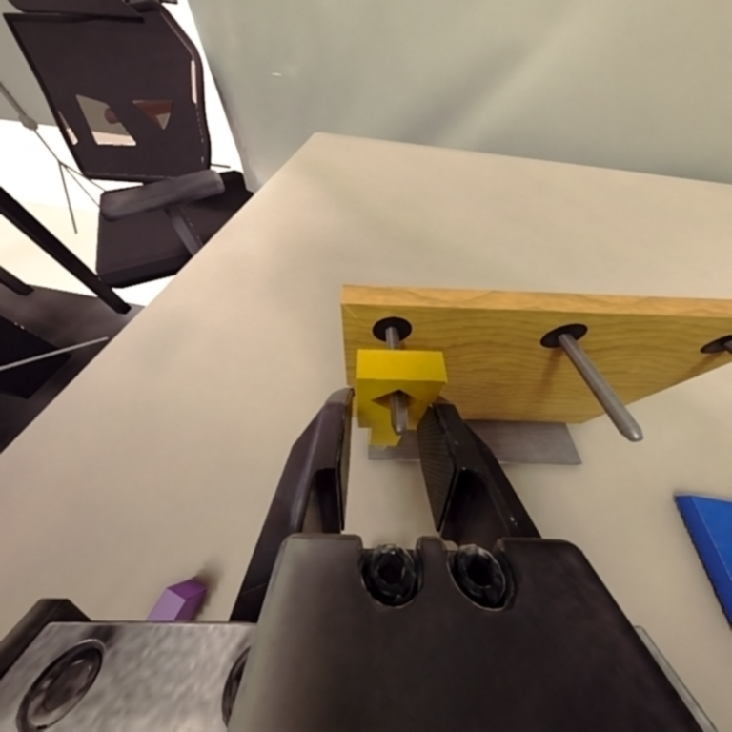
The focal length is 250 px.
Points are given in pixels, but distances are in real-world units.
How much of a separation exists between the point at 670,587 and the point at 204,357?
0.353 meters

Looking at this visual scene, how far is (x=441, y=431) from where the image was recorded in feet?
0.223

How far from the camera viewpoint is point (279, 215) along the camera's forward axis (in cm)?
33.6

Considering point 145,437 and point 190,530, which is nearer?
point 190,530

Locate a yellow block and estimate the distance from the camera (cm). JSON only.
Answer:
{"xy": [417, 381], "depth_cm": 6.8}

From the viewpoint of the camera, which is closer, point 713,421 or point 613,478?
point 613,478

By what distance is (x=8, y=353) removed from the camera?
0.911 meters

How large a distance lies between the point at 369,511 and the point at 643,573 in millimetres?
166

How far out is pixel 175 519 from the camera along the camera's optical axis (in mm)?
152

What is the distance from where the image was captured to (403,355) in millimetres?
72

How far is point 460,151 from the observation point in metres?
0.479

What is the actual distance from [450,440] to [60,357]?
5.487 feet

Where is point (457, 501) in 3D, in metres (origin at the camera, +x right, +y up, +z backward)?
(0.022, -0.034, -0.061)

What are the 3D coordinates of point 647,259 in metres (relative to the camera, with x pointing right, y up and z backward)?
(0.357, 0.135, -0.311)

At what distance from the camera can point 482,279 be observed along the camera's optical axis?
280mm

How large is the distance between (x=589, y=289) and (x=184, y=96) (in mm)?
989

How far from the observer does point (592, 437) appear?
0.617 feet

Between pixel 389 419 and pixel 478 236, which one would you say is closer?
pixel 389 419
